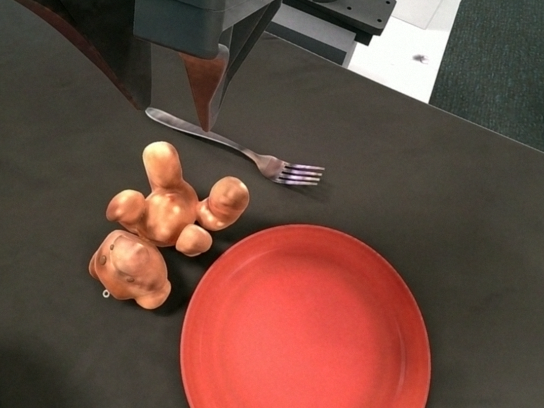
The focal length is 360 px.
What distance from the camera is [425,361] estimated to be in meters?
0.264

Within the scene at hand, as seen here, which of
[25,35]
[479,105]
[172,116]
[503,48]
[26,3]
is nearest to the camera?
[26,3]

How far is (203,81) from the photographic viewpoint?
146 mm

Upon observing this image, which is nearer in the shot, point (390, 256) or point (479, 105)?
point (390, 256)

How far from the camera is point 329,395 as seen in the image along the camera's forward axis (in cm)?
26.2

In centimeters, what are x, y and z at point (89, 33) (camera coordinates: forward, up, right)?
(14.3, 6.6, -7.1)

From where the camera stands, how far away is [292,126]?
1.234ft

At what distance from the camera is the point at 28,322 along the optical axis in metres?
0.264

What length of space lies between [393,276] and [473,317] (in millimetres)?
85

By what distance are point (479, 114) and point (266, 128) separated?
3.681 ft

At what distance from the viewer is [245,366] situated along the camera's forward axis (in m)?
0.264

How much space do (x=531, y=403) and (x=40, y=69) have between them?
535 mm

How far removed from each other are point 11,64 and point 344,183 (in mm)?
351

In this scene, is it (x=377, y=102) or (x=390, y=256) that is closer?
(x=390, y=256)

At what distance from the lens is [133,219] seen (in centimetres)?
26.2

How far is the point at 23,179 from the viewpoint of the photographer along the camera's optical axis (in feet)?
1.029

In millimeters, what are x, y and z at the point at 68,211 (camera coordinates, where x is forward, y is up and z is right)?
(306, -6, -170)
